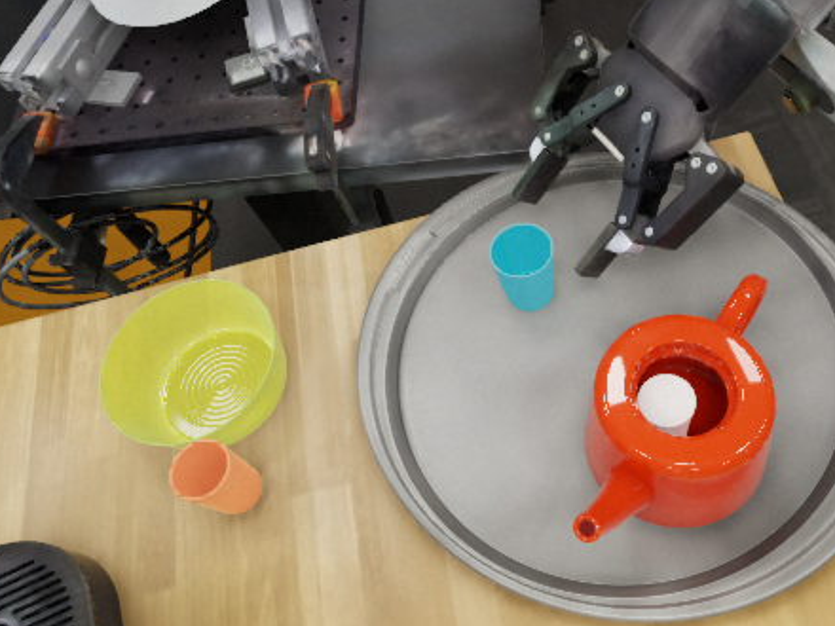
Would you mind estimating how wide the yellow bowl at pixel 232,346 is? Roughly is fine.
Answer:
5 inches.
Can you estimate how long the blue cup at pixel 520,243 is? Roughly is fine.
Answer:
2 inches.
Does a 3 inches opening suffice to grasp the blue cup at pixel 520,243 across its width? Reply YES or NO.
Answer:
YES.
